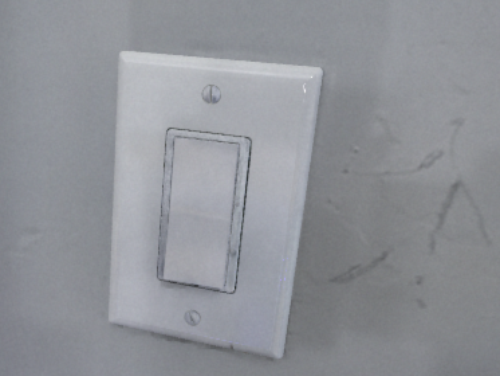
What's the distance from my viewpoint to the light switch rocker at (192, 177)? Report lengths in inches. 7.5 in
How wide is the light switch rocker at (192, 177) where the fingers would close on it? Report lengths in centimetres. 2.6 cm
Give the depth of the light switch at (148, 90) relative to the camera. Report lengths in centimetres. 18.8 cm
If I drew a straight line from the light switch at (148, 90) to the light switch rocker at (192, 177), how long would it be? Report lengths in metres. 0.039 m
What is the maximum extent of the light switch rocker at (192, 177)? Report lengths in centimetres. 6.0 cm
